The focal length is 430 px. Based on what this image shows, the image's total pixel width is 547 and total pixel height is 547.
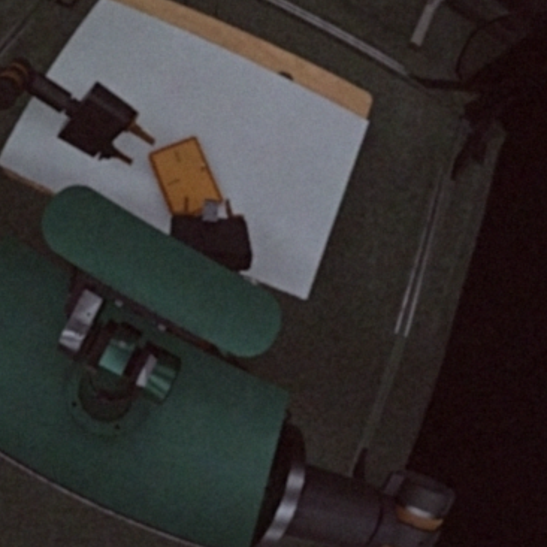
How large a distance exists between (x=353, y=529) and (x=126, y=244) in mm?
390

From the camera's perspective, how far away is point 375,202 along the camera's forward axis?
1.731m

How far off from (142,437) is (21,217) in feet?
4.465

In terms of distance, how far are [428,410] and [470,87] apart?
4.667ft

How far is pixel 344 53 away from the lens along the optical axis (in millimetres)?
1746

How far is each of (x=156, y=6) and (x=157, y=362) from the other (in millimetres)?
1071

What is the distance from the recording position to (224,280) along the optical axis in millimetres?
249

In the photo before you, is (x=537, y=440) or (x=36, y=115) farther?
(x=537, y=440)

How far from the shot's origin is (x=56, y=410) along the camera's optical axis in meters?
0.312

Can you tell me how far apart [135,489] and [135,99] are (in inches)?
34.19

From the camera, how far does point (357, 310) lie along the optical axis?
5.507 feet

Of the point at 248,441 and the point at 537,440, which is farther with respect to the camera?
the point at 537,440

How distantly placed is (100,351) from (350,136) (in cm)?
96.2

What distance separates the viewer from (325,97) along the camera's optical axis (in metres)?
1.070

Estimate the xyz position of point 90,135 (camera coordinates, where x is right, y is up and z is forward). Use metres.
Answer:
(-0.342, 0.241, 0.713)

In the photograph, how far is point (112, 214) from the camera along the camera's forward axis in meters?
0.235

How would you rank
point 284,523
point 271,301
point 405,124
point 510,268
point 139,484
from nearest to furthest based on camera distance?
point 271,301, point 139,484, point 284,523, point 510,268, point 405,124

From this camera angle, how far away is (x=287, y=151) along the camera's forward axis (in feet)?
3.318

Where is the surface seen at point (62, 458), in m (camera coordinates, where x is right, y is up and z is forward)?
(-0.172, -0.147, 0.296)

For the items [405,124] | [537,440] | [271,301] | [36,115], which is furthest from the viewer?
[405,124]

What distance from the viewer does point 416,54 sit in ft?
6.069

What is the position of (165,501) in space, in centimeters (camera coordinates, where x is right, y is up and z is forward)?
(-9.4, -18.6, 31.5)

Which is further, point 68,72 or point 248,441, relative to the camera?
point 68,72
